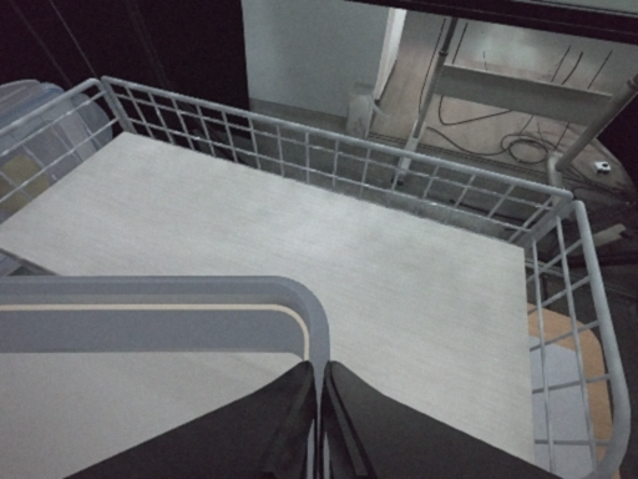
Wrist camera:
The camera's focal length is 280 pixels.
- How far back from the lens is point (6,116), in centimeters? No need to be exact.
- 25 cm
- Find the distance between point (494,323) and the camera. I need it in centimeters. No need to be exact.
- 18 cm
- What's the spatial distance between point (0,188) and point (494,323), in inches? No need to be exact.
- 17 in
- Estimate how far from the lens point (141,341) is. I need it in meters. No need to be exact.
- 0.13 m
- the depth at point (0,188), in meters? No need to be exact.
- 0.26 m
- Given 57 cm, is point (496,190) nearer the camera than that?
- no
